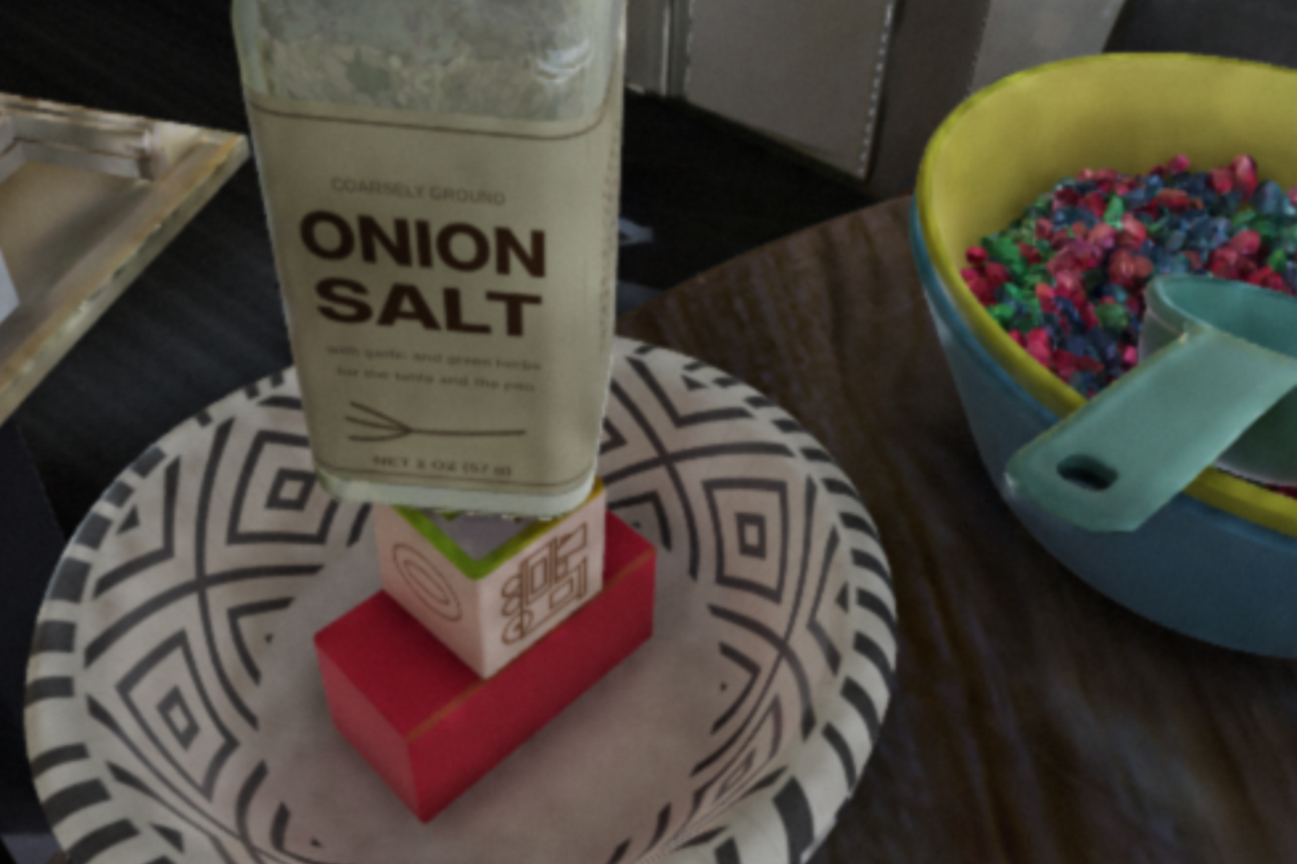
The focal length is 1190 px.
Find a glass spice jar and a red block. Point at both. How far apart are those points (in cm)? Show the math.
Glass spice jar: pixel (450, 228), depth ≈ 14.9 cm
Red block: pixel (429, 735), depth ≈ 20.3 cm
Offset across the image ≈ 8.5 cm
Depth offset = 20.3 − 14.9 = 5.4 cm
Straight-line distance = √(offset across the image² + depth offset²) = √(8.5² + 5.4²) = 10.1 cm
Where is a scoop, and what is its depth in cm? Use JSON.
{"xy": [1290, 373], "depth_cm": 22.7}
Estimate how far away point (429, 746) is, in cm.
20.4
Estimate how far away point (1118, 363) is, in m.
0.279
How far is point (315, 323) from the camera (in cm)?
15.9
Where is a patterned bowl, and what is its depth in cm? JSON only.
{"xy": [743, 659], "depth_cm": 24.3}
